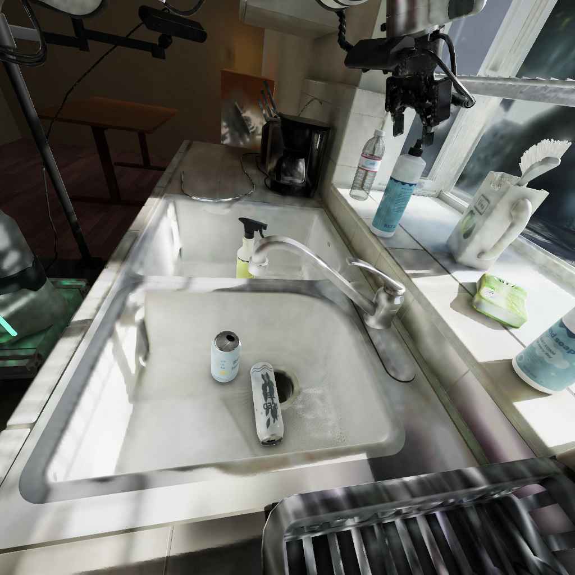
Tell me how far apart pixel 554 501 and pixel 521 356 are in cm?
16.4

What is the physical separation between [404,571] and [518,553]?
0.444ft

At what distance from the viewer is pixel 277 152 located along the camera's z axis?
3.524 feet

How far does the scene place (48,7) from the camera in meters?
0.37

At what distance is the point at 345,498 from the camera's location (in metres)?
0.21

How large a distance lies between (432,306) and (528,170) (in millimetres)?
284

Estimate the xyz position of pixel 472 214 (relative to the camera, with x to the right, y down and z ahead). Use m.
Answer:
(0.420, -0.165, 0.583)

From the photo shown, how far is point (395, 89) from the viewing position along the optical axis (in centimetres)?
51.4

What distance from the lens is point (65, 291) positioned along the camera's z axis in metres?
0.66

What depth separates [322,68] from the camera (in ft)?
3.50

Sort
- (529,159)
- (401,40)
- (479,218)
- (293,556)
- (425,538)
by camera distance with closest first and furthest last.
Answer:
1. (293,556)
2. (425,538)
3. (401,40)
4. (529,159)
5. (479,218)

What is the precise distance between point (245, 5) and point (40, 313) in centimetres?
110.8

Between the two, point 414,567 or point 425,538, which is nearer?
point 414,567

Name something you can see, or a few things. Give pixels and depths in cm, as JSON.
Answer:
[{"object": "white jug", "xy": [502, 223], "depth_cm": 52.2}, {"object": "black dish rack", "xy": [334, 507], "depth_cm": 20.2}, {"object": "blue soap bottle", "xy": [383, 216], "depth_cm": 60.9}, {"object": "coffee jug", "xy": [287, 163], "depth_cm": 96.2}, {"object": "black coffee maker", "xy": [311, 137], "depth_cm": 91.8}]

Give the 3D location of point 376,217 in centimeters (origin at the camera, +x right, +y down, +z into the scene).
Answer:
(21.7, -17.1, 62.7)

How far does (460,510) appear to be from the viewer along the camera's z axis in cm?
28.8

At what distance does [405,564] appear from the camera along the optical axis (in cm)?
25.5

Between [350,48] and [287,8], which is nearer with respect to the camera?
[350,48]
